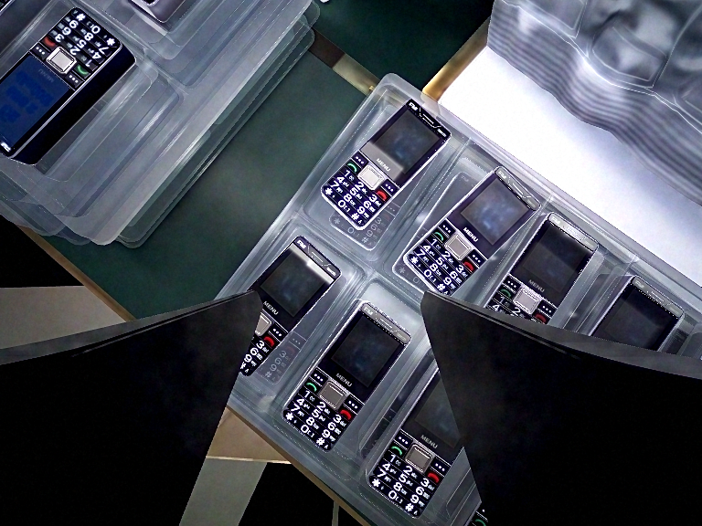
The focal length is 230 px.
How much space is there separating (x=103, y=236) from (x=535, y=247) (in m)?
0.38

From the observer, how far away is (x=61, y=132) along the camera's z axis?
174mm

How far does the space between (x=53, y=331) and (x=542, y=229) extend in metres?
1.70

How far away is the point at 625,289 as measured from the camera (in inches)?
7.52

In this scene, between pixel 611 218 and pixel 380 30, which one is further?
pixel 380 30

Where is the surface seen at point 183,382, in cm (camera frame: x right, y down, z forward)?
(-4.3, 3.1, 5.9)

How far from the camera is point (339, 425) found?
0.18m

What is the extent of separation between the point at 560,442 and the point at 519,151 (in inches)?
11.13

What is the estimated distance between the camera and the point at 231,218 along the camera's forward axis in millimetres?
253

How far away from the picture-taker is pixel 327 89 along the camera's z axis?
0.26 metres

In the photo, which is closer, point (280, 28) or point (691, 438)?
point (691, 438)

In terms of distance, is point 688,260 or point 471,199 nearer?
point 471,199

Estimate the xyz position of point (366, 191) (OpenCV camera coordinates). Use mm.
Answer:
(14, -61, 196)

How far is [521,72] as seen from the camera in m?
0.24

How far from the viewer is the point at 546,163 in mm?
236

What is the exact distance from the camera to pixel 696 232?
23.1cm

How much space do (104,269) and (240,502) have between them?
1.22 meters
